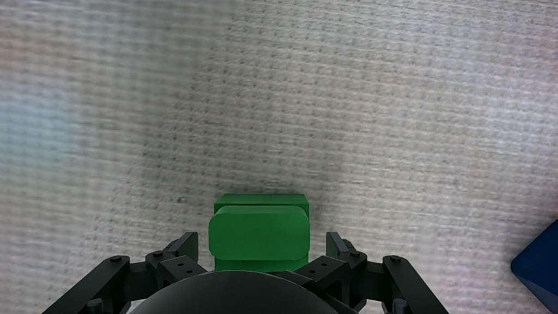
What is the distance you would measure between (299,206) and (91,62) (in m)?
0.191

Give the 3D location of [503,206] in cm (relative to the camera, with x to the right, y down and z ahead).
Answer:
(17.6, 3.9, 22.5)

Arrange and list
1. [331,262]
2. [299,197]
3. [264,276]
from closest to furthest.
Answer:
[264,276] → [331,262] → [299,197]

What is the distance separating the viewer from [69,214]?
22.8cm

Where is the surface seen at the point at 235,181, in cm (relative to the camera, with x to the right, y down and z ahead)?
(-3.4, 1.9, 22.4)

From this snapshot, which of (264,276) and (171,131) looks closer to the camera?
(264,276)

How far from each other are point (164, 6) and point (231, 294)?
0.730 feet

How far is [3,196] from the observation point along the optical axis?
22.6 centimetres

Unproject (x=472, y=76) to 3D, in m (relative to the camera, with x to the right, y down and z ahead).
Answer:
(0.145, -0.061, 0.216)

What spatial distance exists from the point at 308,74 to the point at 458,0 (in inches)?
4.87

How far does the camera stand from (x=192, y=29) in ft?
0.707

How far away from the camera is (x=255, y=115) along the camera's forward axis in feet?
0.721

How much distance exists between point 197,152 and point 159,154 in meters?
0.030

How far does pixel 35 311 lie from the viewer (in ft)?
0.759

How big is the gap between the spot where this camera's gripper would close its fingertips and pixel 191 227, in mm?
65

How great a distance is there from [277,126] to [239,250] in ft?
0.315

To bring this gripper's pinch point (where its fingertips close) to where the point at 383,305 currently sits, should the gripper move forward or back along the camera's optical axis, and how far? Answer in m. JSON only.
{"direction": "back", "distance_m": 0.059}

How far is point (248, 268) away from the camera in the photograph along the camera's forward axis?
191mm

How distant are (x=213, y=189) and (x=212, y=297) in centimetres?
16.9

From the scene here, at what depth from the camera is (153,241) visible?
0.749 ft

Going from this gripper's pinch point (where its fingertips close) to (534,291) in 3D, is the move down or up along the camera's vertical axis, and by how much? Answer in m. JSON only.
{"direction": "down", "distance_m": 0.044}

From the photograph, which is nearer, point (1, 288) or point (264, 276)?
point (264, 276)

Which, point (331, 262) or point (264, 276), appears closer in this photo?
point (264, 276)

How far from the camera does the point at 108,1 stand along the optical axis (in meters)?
0.215

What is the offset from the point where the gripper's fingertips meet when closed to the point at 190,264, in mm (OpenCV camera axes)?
(-27, -13, -74)

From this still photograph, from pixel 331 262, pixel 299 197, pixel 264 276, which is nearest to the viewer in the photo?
pixel 264 276

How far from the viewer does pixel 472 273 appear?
229 millimetres
